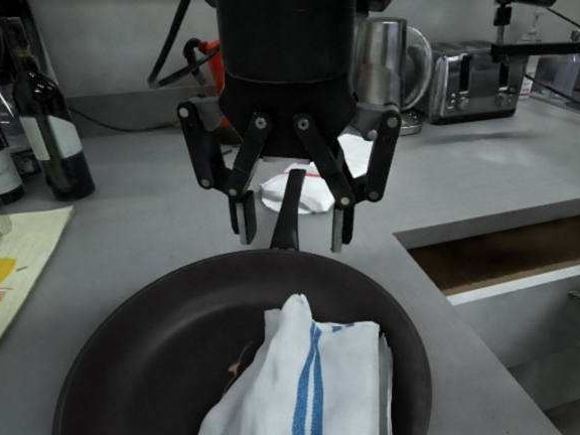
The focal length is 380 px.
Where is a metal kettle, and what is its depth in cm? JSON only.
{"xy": [374, 87], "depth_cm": 97.4}
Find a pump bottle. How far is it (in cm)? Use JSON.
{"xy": [524, 39], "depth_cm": 115.9}
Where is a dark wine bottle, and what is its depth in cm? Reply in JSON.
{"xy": [69, 181], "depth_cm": 69.1}
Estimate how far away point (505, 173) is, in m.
0.779
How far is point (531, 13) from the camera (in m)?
1.192
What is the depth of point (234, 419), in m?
0.314
